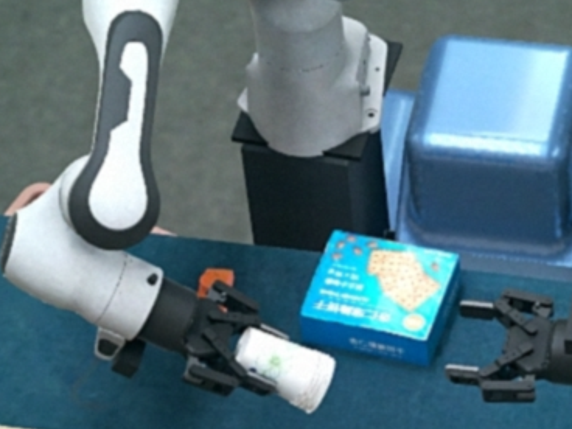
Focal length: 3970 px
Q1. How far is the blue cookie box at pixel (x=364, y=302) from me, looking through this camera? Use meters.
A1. Approx. 4.77 metres

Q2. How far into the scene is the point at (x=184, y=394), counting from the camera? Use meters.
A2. Approx. 4.77 metres

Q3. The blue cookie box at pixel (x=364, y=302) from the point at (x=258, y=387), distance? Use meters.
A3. Approx. 0.35 metres

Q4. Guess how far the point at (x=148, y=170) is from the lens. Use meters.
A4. Approx. 4.34 metres

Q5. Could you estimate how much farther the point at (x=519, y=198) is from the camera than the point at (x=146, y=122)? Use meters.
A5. Approx. 0.66 metres

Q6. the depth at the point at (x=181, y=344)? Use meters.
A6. Approx. 4.44 metres

